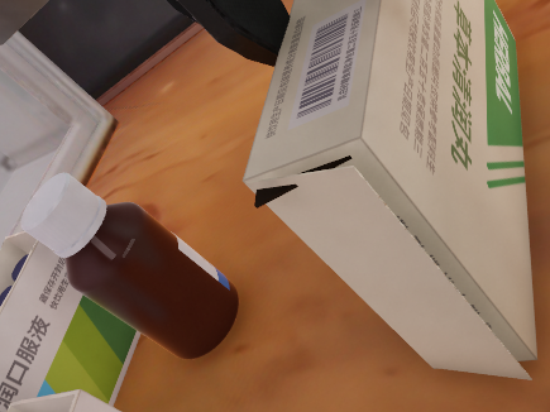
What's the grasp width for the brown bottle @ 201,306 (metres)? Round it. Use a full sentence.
The breadth of the brown bottle @ 201,306 is about 0.04 metres.

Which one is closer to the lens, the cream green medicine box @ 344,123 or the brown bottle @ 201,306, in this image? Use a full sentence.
Between the cream green medicine box @ 344,123 and the brown bottle @ 201,306, the one more in the foreground is the cream green medicine box.

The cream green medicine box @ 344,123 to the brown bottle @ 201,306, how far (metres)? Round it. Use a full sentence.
A straight line from the cream green medicine box @ 344,123 to the brown bottle @ 201,306 would be 0.14 metres long.

